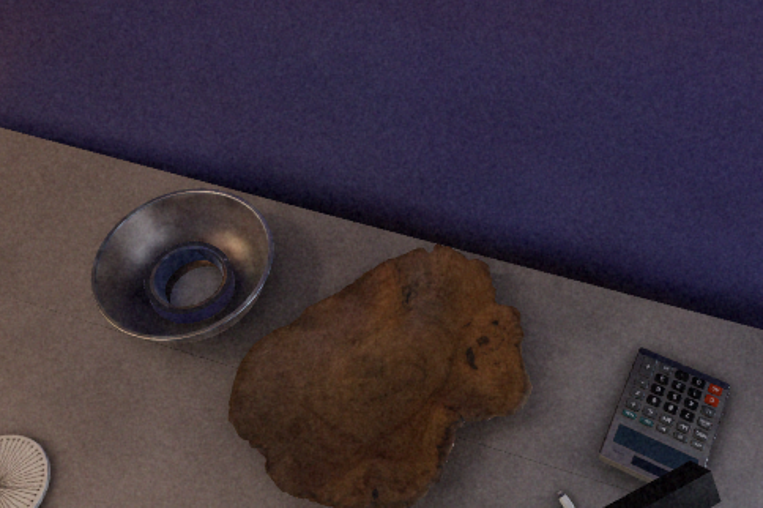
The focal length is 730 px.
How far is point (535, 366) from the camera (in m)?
0.808
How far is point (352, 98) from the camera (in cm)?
77.6
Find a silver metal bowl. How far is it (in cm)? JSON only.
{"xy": [245, 223], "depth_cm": 86.5}
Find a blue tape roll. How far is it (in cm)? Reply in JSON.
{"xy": [167, 268], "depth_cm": 85.9}
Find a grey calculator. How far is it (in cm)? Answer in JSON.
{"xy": [686, 423], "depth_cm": 75.2}
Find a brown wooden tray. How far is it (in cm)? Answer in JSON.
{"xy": [380, 417], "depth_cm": 76.7}
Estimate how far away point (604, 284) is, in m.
0.925
